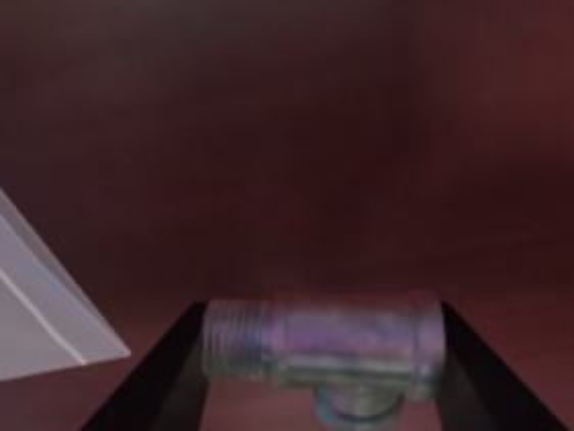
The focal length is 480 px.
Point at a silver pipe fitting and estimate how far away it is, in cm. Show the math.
Pixel: (303, 346)
Edge pixels: (202, 367), (442, 363)
Size in pixels = √((442 - 202)² + (367 - 363)²) = 240 px
True size ≈ 5.3 cm
Distance from the camera = focal length · true size / size in pixels = 480 · 5.3 / 240 = 10.6 cm
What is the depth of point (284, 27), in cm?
10.5
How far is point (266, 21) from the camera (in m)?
0.104
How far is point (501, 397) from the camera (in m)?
0.088
